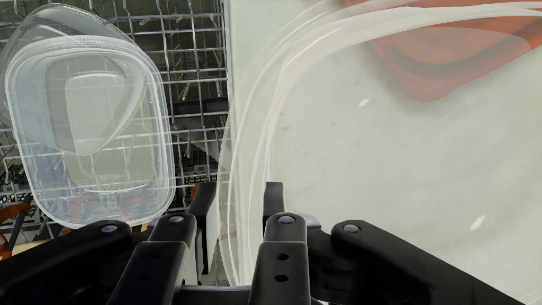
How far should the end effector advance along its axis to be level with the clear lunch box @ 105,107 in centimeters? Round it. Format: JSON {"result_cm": 33}
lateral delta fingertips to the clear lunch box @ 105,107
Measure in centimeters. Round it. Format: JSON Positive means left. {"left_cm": 18}
